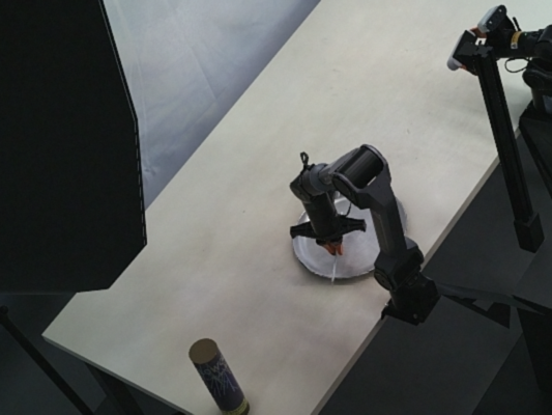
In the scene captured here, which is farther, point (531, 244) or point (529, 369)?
point (529, 369)

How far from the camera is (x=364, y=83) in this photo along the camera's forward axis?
3608mm

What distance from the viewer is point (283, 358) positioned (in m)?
3.16

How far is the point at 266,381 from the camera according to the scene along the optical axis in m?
3.14

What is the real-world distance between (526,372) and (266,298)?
2.274 feet

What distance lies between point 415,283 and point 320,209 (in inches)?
9.90

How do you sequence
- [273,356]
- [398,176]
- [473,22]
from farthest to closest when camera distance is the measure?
1. [473,22]
2. [398,176]
3. [273,356]

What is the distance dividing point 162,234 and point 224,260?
7.43 inches

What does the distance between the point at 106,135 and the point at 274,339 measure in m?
1.20

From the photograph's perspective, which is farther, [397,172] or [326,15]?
[326,15]

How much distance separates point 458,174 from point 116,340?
0.84 metres

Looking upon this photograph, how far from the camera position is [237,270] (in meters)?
3.35

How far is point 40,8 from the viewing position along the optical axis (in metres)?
1.97

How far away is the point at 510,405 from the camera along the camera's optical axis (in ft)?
11.47

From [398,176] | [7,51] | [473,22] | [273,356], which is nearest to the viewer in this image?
[7,51]

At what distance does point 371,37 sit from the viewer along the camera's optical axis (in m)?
3.70

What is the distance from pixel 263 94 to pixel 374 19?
0.34 m

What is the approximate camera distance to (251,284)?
3313mm

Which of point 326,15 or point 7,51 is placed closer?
point 7,51

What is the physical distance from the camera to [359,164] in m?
2.83

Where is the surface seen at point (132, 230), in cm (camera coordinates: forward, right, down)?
(228.5, -21.9, 3.5)

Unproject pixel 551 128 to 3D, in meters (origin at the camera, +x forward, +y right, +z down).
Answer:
(3.333, 0.613, -0.176)

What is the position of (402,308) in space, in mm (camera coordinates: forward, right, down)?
(3107, 262, 209)
